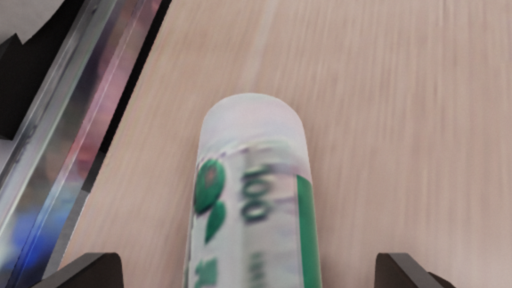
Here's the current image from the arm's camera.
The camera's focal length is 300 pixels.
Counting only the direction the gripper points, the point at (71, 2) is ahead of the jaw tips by 11 cm.
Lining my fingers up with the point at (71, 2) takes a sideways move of 11 cm left.
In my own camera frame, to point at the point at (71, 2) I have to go up.
